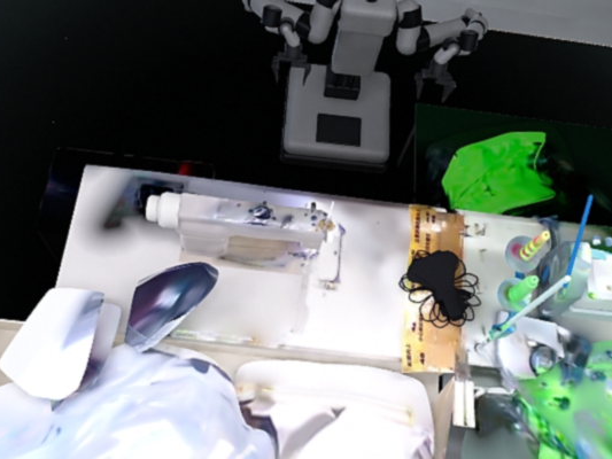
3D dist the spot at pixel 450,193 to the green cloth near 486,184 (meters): 0.14
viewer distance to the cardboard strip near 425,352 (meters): 2.09
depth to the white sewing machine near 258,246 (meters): 2.18
